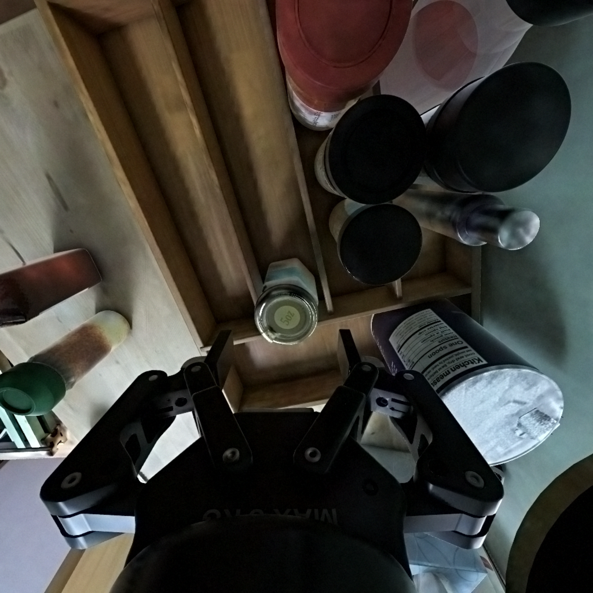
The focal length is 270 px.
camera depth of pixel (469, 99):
4.2 in
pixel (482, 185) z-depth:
4.7 in
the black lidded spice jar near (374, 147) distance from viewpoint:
5.0 in
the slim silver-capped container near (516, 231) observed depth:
4.4 in
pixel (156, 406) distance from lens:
5.1 in
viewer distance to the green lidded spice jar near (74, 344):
9.6 in
